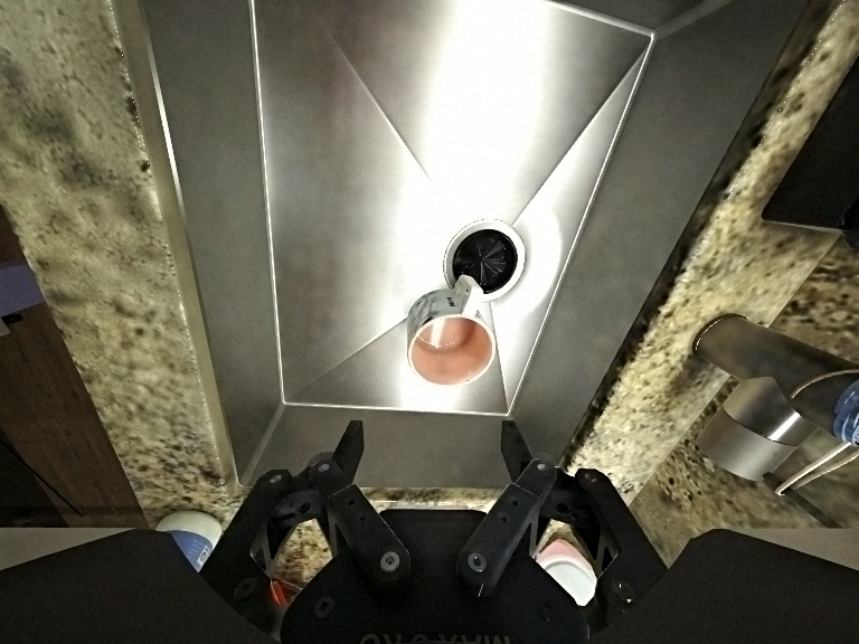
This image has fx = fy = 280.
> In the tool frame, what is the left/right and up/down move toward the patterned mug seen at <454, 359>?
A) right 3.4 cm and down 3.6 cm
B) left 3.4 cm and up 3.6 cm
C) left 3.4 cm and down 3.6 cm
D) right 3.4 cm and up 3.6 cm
A
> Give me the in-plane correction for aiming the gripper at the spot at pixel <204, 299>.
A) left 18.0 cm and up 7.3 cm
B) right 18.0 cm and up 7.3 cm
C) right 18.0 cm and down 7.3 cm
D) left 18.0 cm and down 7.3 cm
A
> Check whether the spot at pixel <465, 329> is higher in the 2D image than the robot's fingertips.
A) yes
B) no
A
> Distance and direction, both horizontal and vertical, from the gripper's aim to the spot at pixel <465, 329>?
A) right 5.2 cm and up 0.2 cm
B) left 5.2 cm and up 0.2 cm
A
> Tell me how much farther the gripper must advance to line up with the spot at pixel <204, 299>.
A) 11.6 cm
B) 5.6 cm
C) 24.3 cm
B
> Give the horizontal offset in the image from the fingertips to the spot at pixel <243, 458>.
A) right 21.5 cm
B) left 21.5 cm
B
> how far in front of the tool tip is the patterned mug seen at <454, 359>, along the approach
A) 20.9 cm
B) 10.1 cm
A
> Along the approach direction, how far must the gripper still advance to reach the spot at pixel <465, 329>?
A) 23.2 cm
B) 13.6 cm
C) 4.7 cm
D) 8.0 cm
A
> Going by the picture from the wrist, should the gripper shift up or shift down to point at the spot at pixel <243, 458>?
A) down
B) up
A
